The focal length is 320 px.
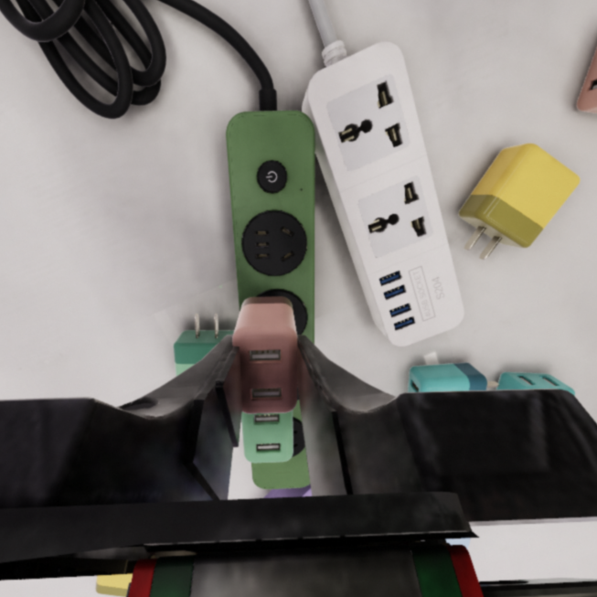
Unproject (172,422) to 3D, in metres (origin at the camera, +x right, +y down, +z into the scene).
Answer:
(-0.025, 0.024, 0.060)

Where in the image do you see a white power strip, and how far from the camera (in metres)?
[355, 122], 0.162 metres

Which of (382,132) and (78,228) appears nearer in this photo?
(382,132)

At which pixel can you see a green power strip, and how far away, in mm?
[264,237], 176 mm

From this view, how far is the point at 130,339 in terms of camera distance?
0.221 m

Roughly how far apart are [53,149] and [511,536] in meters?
0.489

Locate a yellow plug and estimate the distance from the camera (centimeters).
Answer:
(524,171), 18.1 centimeters

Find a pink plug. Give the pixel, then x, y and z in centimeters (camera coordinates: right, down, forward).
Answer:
(277, 335), at (-0.9, 1.5, 12.5)

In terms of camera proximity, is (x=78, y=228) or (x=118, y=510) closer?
(x=118, y=510)

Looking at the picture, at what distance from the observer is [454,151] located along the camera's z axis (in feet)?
0.658

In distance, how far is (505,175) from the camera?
0.603ft

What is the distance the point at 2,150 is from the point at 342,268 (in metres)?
0.219

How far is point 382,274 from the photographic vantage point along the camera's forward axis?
0.188 m

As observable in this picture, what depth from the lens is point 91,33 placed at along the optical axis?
0.514ft

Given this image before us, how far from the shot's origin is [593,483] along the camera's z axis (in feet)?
0.105

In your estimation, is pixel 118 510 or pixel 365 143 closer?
pixel 118 510

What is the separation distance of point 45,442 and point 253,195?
0.512 feet

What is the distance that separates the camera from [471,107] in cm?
19.4

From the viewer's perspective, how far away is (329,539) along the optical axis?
2.7 centimetres

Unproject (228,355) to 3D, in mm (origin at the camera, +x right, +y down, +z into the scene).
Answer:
(-26, 21, 115)
